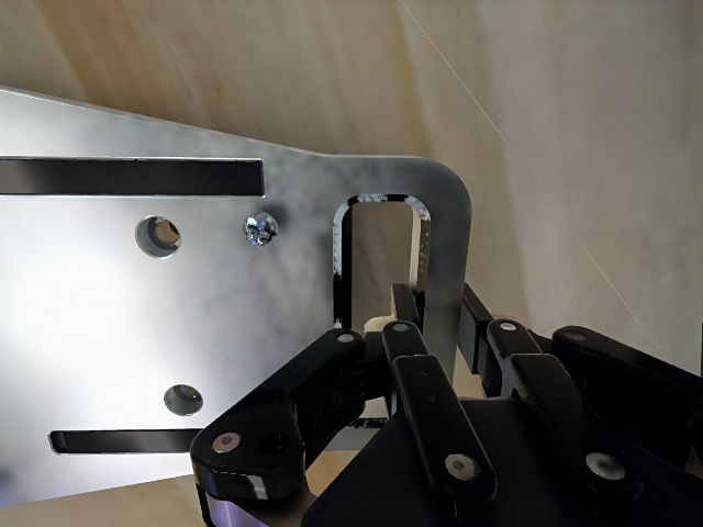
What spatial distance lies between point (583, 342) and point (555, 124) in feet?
0.429

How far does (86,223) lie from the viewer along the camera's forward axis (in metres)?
0.133

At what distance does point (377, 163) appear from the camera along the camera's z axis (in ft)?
0.425

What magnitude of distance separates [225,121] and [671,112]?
0.231 meters

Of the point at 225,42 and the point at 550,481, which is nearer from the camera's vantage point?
the point at 550,481

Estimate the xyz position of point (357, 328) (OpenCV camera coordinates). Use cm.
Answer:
(0.3, 3.7, 21.5)

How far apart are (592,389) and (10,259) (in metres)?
0.203

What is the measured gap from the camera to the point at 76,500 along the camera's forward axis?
21.9 cm

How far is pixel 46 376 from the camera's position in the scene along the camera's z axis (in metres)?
0.151

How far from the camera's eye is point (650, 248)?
9.19 inches

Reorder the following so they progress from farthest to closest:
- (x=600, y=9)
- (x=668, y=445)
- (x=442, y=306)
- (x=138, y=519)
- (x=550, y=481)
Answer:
(x=138, y=519)
(x=600, y=9)
(x=442, y=306)
(x=668, y=445)
(x=550, y=481)

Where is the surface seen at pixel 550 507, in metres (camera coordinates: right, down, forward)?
(0.035, 0.043, 0.067)

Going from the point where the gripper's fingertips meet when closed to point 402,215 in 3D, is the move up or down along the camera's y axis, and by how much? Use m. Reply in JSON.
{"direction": "up", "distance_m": 0.042}

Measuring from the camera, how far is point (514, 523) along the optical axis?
6.4 cm

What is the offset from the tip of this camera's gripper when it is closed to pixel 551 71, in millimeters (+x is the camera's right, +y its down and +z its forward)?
(63, -111, 17)

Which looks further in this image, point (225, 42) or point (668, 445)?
point (225, 42)

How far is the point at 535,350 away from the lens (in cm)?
10.8

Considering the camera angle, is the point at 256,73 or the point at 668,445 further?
the point at 256,73

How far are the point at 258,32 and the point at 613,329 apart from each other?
269 mm

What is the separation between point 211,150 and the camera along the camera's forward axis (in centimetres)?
12.6

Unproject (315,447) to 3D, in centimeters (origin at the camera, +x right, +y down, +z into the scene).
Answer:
(-1.0, 5.0, 10.5)

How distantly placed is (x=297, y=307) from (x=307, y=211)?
0.123 feet

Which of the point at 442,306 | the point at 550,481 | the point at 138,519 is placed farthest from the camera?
the point at 138,519

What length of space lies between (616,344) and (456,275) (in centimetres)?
5.3

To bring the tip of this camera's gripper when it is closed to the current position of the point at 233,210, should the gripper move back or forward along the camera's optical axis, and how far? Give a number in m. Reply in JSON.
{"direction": "back", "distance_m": 0.036}

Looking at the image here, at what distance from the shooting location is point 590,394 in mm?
122

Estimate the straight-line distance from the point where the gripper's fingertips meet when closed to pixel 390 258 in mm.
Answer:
43
